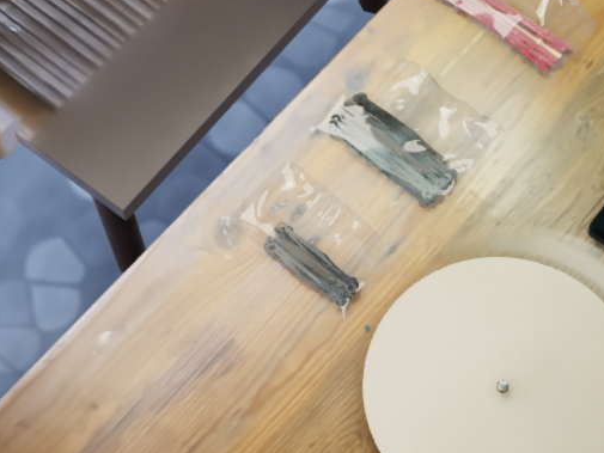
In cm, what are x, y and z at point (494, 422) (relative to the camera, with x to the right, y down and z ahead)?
(14.3, 14.6, 120.1)

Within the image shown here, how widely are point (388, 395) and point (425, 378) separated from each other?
3.1 centimetres

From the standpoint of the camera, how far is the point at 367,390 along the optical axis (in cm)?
121.3

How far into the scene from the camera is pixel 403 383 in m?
1.214

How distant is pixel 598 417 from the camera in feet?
3.938

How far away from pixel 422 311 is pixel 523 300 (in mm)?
78

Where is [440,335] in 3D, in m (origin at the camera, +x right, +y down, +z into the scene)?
(0.106, 0.083, 1.227)

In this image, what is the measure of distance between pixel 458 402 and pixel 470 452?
1.54 inches

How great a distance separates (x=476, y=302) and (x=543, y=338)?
0.189 ft

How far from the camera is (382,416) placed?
3.953 feet

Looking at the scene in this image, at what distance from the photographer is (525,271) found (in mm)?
1245

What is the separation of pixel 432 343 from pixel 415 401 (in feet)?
0.154

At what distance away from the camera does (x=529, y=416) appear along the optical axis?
120.2 cm

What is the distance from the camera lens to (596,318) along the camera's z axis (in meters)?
1.229

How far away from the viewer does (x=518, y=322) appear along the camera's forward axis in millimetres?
1230

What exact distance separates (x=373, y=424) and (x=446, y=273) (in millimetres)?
133

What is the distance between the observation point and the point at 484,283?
124.2cm

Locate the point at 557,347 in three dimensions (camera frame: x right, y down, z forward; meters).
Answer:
(0.194, 0.092, 1.222)
